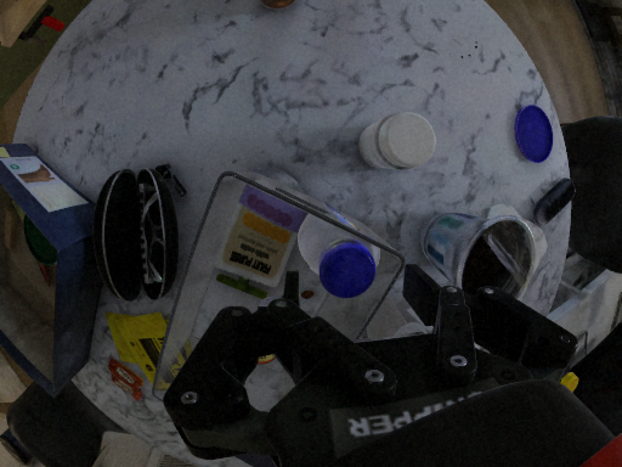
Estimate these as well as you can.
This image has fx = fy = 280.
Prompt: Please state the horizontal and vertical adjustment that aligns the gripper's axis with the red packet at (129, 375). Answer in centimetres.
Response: 33.1 centimetres left, 26.0 centimetres down

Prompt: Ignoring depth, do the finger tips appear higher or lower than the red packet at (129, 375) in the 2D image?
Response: higher

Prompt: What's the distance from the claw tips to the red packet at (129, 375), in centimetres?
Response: 45.0 centimetres

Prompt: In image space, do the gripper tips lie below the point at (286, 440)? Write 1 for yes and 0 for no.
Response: 0

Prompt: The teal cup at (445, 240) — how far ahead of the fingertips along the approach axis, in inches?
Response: 3.5 inches

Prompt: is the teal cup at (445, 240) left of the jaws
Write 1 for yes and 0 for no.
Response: 0

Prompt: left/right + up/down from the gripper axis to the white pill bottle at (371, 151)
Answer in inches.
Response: 1.5 inches right, 3.2 inches up

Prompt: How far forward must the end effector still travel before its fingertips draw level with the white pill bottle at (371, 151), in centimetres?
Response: 11.1 centimetres

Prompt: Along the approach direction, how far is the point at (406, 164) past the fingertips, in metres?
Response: 0.067 metres

